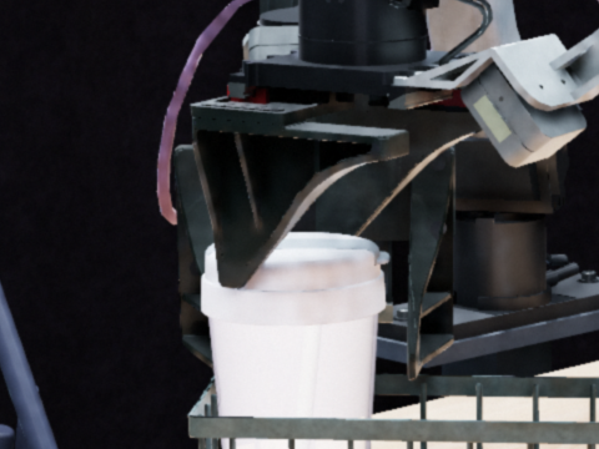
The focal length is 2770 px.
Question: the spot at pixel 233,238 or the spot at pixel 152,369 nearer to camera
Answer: The spot at pixel 233,238.

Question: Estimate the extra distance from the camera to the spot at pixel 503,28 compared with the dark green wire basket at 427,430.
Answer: About 0.50m.

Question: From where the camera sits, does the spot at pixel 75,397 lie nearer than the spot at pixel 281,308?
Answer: No.

